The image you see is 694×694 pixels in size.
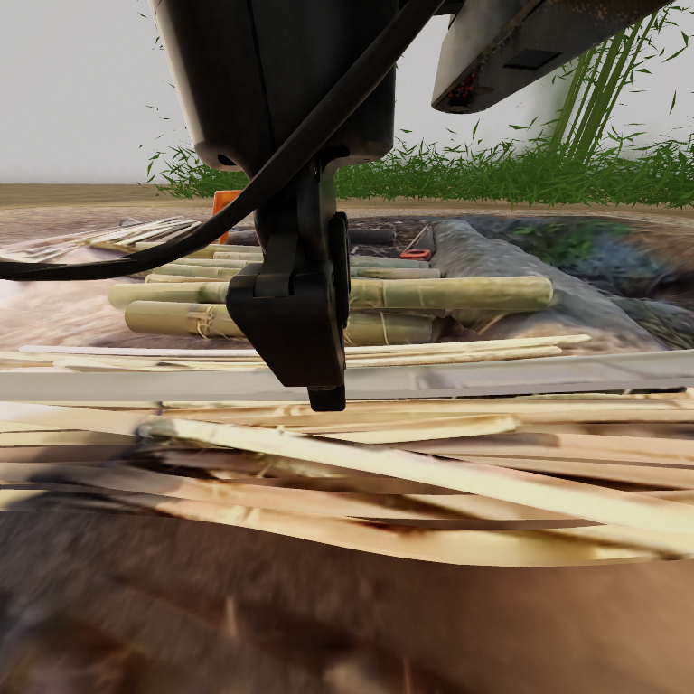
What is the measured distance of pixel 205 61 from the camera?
0.063 metres

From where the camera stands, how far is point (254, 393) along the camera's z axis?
0.509 ft

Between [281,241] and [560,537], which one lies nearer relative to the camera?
[281,241]

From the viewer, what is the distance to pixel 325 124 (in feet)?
0.200

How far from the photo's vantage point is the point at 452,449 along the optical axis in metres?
0.240

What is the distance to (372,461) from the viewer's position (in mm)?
227

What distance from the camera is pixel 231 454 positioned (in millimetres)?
259

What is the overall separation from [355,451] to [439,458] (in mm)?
75

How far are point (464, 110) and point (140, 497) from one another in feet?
1.306

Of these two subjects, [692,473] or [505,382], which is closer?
[505,382]

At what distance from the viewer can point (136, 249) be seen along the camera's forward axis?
3.350 feet

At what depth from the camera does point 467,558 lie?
168 millimetres

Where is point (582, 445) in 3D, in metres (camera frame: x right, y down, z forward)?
(0.221, 0.092, 0.233)

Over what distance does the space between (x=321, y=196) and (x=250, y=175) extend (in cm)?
2.2

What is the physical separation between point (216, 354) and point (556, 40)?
1.714 ft

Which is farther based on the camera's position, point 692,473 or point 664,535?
point 692,473

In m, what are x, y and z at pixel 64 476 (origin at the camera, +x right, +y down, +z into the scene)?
(-0.286, 0.131, 0.251)
